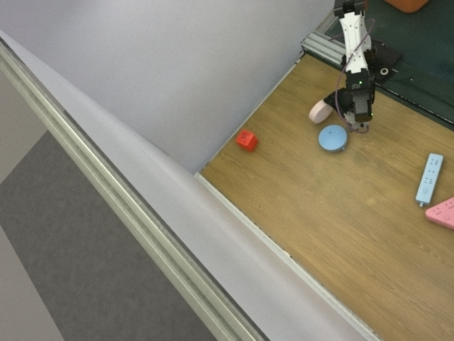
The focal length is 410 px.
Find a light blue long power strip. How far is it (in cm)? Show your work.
Location: (431, 169)
Opposite edges: (420, 206), (436, 154)
Span in pixels = √((436 − 420)² + (206 − 154)²) = 54 px
Actual span ≈ 18.7 cm
Distance = focal length × actual span ÷ span in pixels = 410 × 18.7 ÷ 54 = 142.0 cm
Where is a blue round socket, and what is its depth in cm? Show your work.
Location: (327, 138)
Opposite edges: (318, 138), (347, 138)
Span in pixels = 347 − 318 = 29 px
Actual span ≈ 10.5 cm
Distance = focal length × actual span ÷ span in pixels = 410 × 10.5 ÷ 29 = 148.4 cm
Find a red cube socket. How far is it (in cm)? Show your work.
Location: (243, 140)
Opposite edges: (238, 135), (255, 145)
Span in pixels = √((255 − 238)² + (145 − 135)²) = 20 px
Actual span ≈ 8.2 cm
Distance = focal length × actual span ÷ span in pixels = 410 × 8.2 ÷ 20 = 168.1 cm
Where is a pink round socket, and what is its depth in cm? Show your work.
Location: (317, 112)
Opposite edges: (312, 121), (326, 104)
Span in pixels = √((326 − 312)² + (121 − 104)²) = 22 px
Actual span ≈ 8.3 cm
Distance = focal length × actual span ÷ span in pixels = 410 × 8.3 ÷ 22 = 154.7 cm
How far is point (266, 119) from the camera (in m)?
1.754
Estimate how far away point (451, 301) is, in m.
1.240
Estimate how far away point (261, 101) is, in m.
1.825
